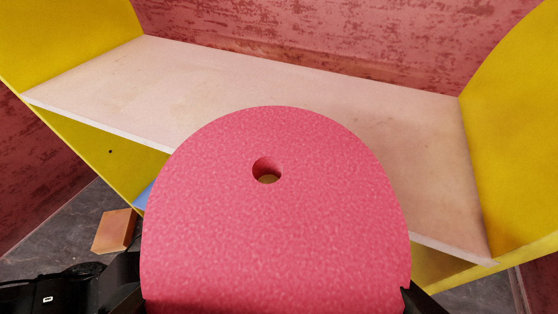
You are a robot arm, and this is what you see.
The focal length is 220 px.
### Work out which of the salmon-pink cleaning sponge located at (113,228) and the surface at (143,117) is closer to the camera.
surface at (143,117)

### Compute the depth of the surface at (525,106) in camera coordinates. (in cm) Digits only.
15.6

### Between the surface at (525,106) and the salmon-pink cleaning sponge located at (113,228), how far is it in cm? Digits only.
73.3

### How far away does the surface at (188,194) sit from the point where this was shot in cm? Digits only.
8.6

